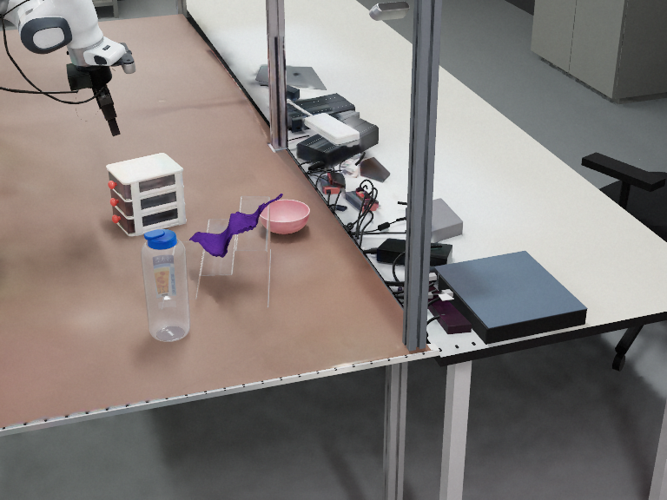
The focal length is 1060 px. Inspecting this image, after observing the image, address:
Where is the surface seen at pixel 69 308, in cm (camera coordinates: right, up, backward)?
(-60.4, -13.4, -242.8)

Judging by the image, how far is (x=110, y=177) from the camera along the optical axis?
108.40 inches

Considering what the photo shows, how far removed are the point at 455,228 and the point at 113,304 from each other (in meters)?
0.898

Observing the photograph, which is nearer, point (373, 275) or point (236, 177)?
point (373, 275)

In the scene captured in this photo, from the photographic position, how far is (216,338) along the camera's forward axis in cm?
231.5

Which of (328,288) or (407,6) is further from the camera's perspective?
(328,288)

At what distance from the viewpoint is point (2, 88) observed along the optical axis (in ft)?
7.662

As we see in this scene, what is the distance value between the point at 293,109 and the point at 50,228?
99.6 centimetres

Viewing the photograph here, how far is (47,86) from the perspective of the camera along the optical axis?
376.3 cm

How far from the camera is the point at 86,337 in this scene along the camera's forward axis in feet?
7.617

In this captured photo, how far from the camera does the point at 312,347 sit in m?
2.284

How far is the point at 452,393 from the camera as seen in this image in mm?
2382

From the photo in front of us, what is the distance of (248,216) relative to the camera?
2472mm

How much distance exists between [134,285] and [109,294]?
0.067 meters

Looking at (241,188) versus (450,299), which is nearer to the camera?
(450,299)

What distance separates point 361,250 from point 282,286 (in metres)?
0.288

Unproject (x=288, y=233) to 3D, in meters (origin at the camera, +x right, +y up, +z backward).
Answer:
(-0.116, 0.042, -2.750)
